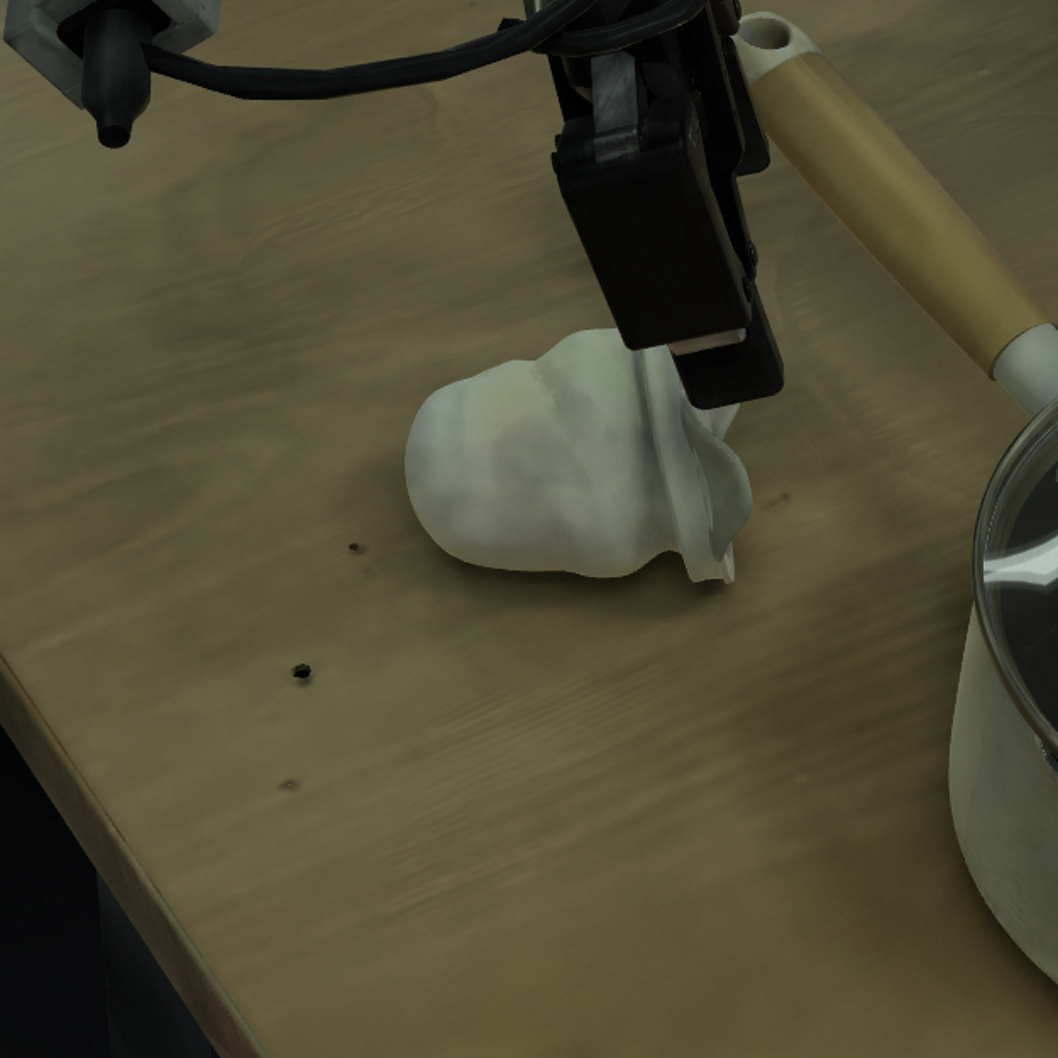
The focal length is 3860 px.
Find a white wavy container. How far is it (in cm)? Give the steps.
Position in the image: (557, 446)
Edges: (574, 571), (586, 330)
Size in the image = √((586 − 574)² + (571 − 330)²) = 241 px
Real size ≈ 5.9 cm
Distance = focal length × real size ÷ size in the image = 3860 × 5.9 ÷ 241 = 94.5 cm
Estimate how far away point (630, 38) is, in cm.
67.4
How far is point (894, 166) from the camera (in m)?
0.96
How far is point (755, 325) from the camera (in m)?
0.84
